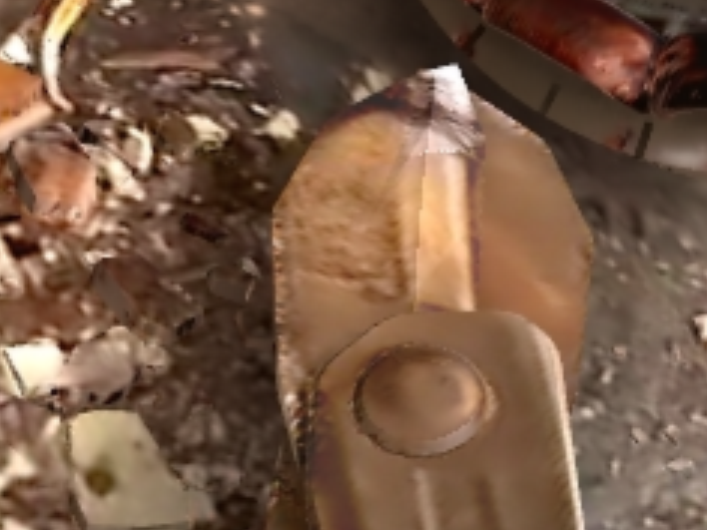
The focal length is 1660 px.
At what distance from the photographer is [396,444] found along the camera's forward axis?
174 millimetres

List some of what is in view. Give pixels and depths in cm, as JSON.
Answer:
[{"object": "pliers", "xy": [408, 363], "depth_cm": 17.9}]

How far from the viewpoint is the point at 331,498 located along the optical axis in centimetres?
17.1

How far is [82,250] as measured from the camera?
22.7 cm

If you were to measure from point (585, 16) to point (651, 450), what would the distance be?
2.41 inches

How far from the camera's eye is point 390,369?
0.179m

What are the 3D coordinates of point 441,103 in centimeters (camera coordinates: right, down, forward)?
(1.2, -2.1, 21.6)

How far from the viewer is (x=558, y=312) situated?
0.195m

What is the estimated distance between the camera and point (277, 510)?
0.588 feet

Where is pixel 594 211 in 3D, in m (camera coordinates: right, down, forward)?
(0.037, -0.008, 0.257)

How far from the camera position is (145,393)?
215 millimetres

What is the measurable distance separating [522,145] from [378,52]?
0.059 m

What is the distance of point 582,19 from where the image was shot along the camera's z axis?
23.1 centimetres

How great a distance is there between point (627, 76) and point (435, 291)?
54mm

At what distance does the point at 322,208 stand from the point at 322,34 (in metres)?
0.070
